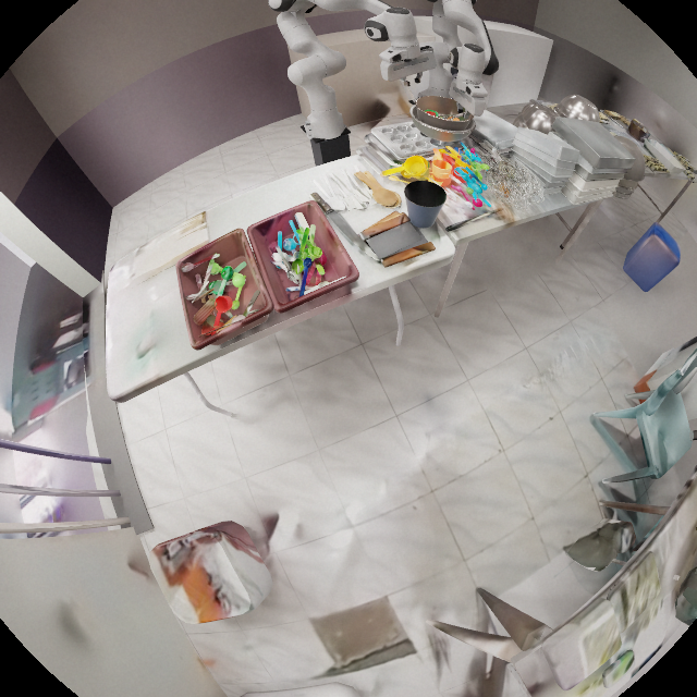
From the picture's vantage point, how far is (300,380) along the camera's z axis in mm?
1503

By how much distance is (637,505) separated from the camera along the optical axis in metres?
0.816

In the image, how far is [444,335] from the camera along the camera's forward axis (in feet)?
4.989

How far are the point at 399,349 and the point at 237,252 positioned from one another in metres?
0.932

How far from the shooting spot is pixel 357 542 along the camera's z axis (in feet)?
3.935

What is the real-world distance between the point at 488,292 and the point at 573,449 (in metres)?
1.001

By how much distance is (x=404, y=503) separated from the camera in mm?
1249

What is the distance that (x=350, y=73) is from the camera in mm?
1800

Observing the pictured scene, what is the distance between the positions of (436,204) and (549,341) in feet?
3.713

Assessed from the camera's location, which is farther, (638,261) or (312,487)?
(638,261)

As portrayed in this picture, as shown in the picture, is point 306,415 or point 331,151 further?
point 306,415

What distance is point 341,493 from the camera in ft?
4.235

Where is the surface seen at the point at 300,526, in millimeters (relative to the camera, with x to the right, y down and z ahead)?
(-228, 836, 1246)

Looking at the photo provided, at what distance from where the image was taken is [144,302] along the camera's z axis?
871 mm

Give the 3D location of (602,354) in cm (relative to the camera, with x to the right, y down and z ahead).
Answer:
(154.1, 3.6, 138.7)

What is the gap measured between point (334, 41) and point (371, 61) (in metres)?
0.366

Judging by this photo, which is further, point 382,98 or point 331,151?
point 382,98
